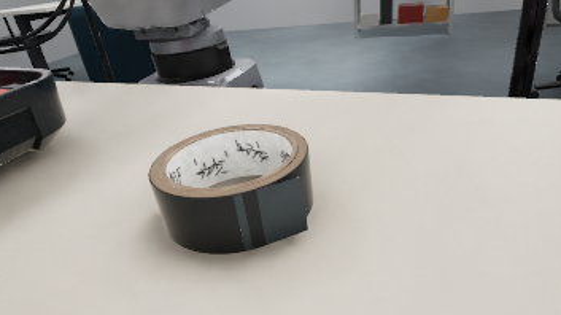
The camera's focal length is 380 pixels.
What's the minimum gripper opening that fits around the black tape roll at column 204, row 155 in cm? Return JSON.
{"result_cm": 4.3}

How far from the camera would you say the black tape roll at column 204, row 155 is in cm? Return JSON.
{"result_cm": 12.9}

